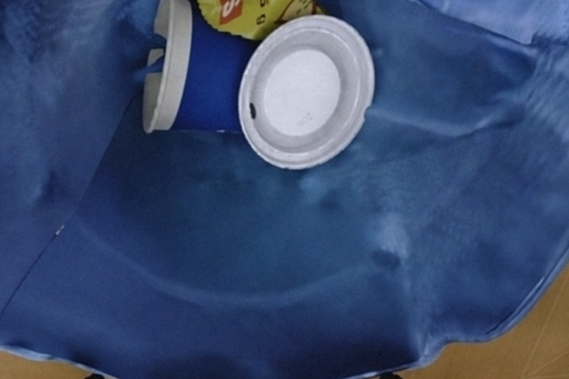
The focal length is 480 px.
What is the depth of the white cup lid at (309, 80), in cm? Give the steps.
Actual span ≈ 9.2 cm
Edges: (277, 165), (334, 18)
Apparent span = √((334 − 277)² + (165 − 18)²) = 158 px
Distance = focal length × actual span / apparent span = 480 × 9.2 / 158 = 27.9 cm
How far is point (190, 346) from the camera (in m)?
0.23
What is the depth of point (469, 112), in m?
0.22
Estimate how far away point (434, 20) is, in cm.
22.9
